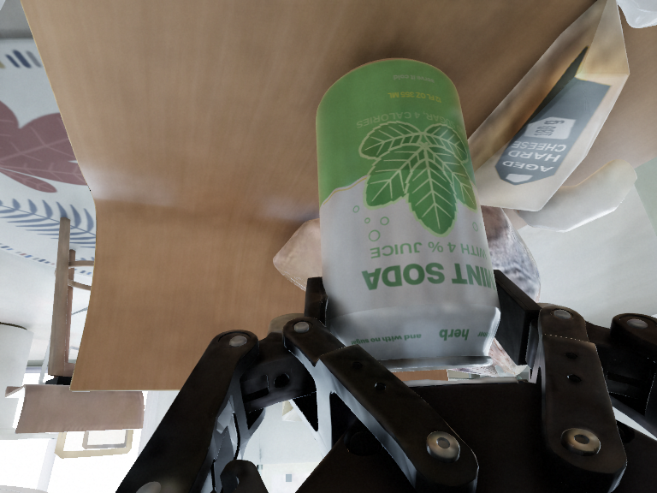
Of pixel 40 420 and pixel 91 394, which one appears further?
pixel 91 394

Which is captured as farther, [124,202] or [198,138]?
[124,202]

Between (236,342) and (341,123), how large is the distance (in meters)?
0.092

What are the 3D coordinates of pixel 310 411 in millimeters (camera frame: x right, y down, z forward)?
(-5, 48, 112)

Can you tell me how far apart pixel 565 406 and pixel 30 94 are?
1185mm

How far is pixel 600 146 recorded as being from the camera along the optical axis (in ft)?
0.780

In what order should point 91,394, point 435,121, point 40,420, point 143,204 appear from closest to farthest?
1. point 435,121
2. point 143,204
3. point 40,420
4. point 91,394

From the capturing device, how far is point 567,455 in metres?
0.066

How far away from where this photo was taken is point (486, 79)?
187 mm

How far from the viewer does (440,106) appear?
14.7cm

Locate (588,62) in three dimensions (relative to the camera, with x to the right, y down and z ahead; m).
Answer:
(0.103, -0.073, 0.152)

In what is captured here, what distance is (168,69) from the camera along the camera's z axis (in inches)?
6.84

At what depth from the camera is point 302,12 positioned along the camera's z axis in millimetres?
152

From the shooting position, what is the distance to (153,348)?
32.2 cm

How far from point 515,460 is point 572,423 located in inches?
0.52

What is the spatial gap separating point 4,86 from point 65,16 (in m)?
1.015

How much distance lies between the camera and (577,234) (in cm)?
172.2
